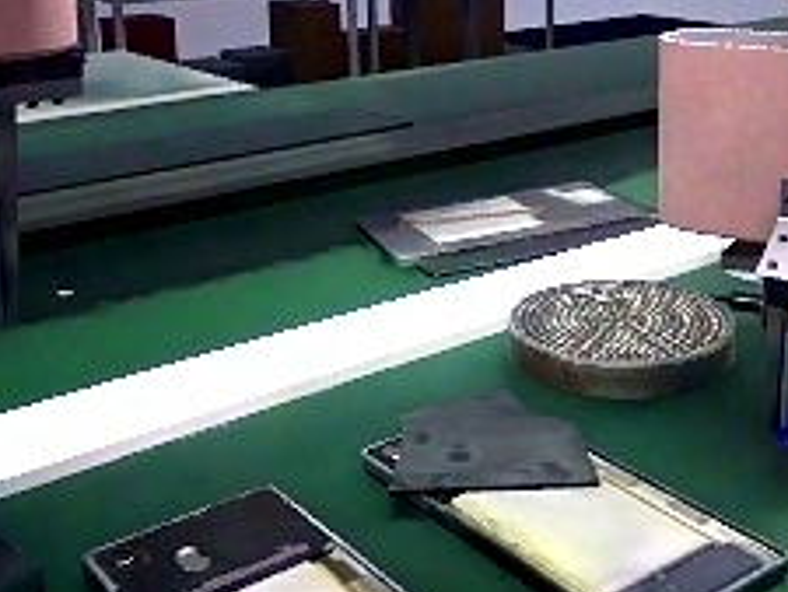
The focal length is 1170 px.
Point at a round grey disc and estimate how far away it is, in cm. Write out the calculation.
Pixel: (579, 338)
Edge pixels: (508, 339), (734, 339)
Apparent size = 734 - 508 = 226 px
Physical size ~ 11.0 cm
Distance = focal length * physical size / apparent size = 1170 * 11.0 / 226 = 56.9 cm
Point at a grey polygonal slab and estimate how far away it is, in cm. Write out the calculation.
Pixel: (499, 436)
Edge pixels: (399, 445), (580, 437)
Apparent size = sqrt((580 - 399)**2 + (445 - 437)**2) = 181 px
Physical size ~ 7.5 cm
Distance = focal length * physical size / apparent size = 1170 * 7.5 / 181 = 48.5 cm
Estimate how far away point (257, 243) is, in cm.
80.6
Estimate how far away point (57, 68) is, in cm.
36.0
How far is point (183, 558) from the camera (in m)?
0.41
